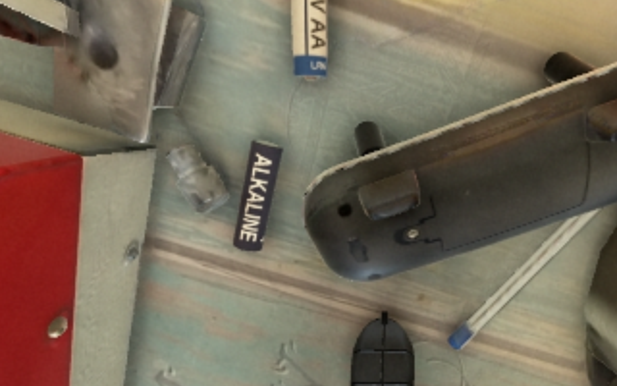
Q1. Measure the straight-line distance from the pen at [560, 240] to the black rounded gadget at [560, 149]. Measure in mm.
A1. Approx. 63 mm

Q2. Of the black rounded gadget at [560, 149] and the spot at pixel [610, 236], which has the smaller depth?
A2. The black rounded gadget at [560, 149]

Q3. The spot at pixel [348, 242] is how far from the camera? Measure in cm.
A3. Approx. 14.6 cm

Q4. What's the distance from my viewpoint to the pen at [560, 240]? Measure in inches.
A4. Approx. 6.6 in

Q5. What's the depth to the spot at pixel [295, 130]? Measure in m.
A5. Approx. 0.184 m

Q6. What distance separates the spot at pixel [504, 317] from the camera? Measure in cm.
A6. Approx. 18.6 cm

